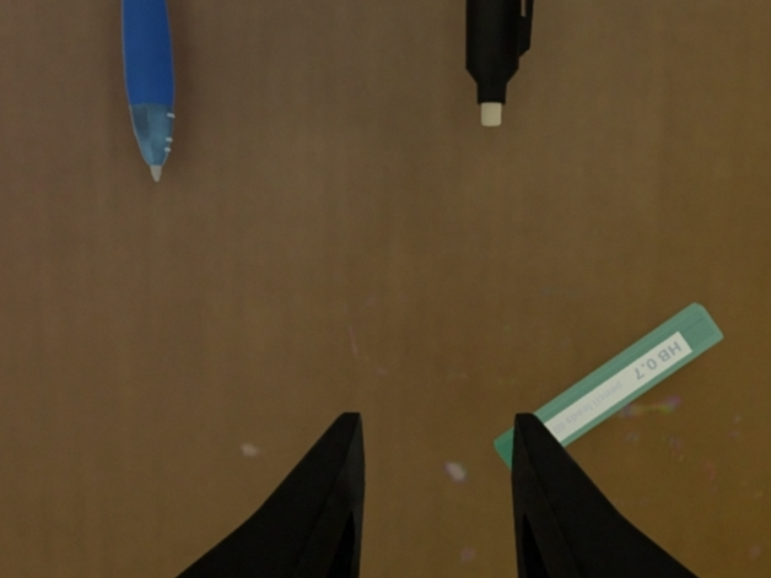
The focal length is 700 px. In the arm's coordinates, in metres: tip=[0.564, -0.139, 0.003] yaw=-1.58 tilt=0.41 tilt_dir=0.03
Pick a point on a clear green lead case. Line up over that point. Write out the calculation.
Clear green lead case: at (580, 404)
Going straight down, the gripper lands at: (443, 340)
Offset right in the image ≈ 0.036 m
Offset up in the image ≈ -0.015 m
Image right, in the arm's axes = (cos(yaw), sin(yaw)) = (cos(-1.58), sin(-1.58)) = (-0.009, -1.000)
Image up, in the arm's axes = (-sin(yaw), cos(yaw)) = (1.000, -0.009)
Move = offset right × image right + offset up × image up = 0.036 × (-0.009, -1.000) + (-0.015) × (1.000, -0.009) = (-0.015, -0.036) m
Target = tip + move = (0.564, -0.139) + (-0.015, -0.036) = (0.549, -0.175) m
Length of the move = √((-0.015)² + (-0.036)²) = 0.039 m
Lined up before the move (within 0.02 m)? 0.039 ≥ 0.02, so no
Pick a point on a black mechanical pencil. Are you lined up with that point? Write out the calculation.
Black mechanical pencil: at (497, 27)
Going straight down, the gripper lands at: (443, 340)
Offset right in the image ≈ 0.011 m
Offset up in the image ≈ 0.072 m
Image right, in the arm's axes = (cos(yaw), sin(yaw)) = (cos(-1.58), sin(-1.58)) = (-0.009, -1.000)
Image up, in the arm's axes = (-sin(yaw), cos(yaw)) = (1.000, -0.009)
Move = offset right × image right + offset up × image up = 0.011 × (-0.009, -1.000) + 0.072 × (1.000, -0.009) = (0.072, -0.012) m
Target = tip + move = (0.564, -0.139) + (0.072, -0.012) = (0.636, -0.151) m
Length of the move = √(0.072² + (-0.012)²) = 0.073 m
Lined up (within 0.02 m)? 0.073 ≥ 0.02, so no
